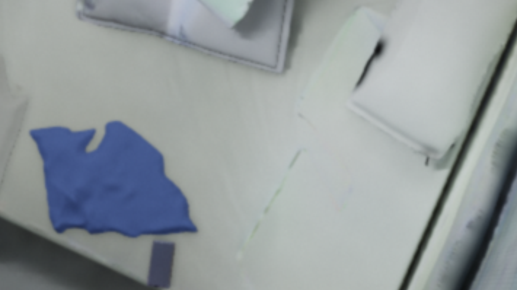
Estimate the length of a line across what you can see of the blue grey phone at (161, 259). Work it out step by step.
Actual size ≈ 15.4 cm
Opposite edges: (157, 286), (164, 240)
Apparent size = √((164 - 157)² + (286 - 240)²) = 47 px
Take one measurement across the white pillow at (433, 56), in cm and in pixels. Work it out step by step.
Actual size ≈ 37.7 cm
Opposite edges: (383, 31), (481, 81)
Apparent size = √((481 - 383)² + (81 - 31)²) = 110 px
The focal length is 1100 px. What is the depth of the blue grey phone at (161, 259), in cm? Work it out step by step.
Distance = focal length · actual size / apparent size = 1100 · 15.4 / 47 = 360.4 cm
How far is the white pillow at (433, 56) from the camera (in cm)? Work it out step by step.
Distance = focal length · actual size / apparent size = 1100 · 37.7 / 110 = 377.0 cm
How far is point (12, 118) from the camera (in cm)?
376.7
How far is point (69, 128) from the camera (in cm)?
377.9
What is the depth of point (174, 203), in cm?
372.3
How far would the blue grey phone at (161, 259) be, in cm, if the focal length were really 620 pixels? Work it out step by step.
Distance = focal length · actual size / apparent size = 620 · 15.4 / 47 = 203.1 cm
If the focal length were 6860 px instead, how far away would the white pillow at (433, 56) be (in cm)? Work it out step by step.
Distance = focal length · actual size / apparent size = 6860 · 37.7 / 110 = 2351.1 cm
